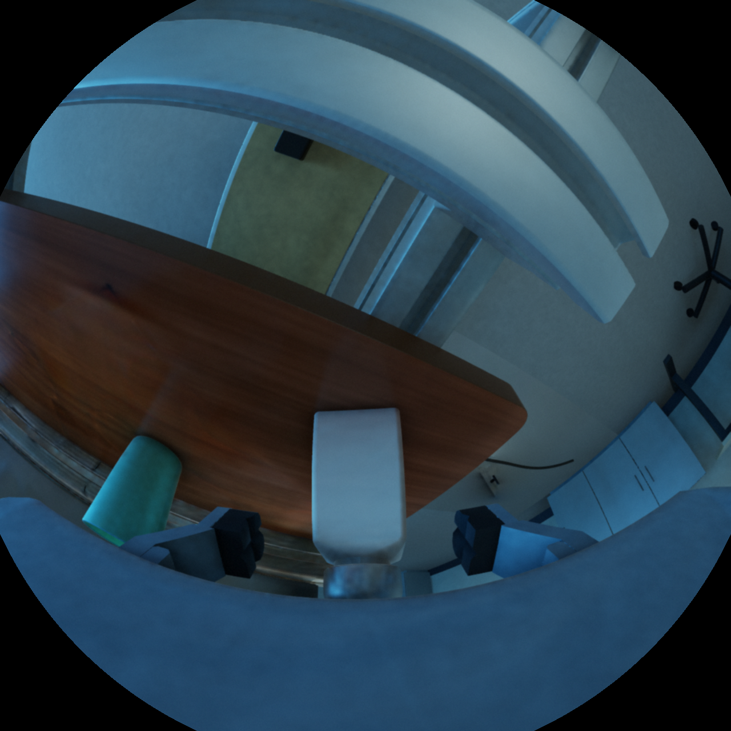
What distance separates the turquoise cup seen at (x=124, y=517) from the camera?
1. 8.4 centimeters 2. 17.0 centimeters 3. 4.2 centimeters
1
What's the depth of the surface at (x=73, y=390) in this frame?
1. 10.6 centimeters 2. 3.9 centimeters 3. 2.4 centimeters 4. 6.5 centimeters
1
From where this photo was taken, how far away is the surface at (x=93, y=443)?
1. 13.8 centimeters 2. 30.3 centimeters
1
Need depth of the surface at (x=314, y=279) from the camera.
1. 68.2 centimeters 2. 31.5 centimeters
1
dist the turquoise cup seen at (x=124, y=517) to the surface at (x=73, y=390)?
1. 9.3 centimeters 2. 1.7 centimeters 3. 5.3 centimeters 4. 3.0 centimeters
1
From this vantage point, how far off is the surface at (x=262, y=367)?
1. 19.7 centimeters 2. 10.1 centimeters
2
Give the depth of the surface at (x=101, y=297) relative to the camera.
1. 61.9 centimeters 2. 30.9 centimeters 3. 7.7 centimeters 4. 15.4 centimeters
3
